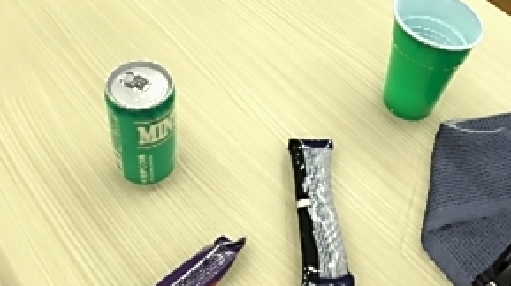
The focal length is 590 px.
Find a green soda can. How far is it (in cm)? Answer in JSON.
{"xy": [133, 124], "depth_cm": 44.7}
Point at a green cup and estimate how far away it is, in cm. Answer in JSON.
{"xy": [435, 57], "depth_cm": 50.7}
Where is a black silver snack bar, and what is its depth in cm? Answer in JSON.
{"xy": [326, 249], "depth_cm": 45.5}
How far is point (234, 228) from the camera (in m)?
0.490
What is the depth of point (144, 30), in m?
0.661
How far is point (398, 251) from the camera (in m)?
0.482
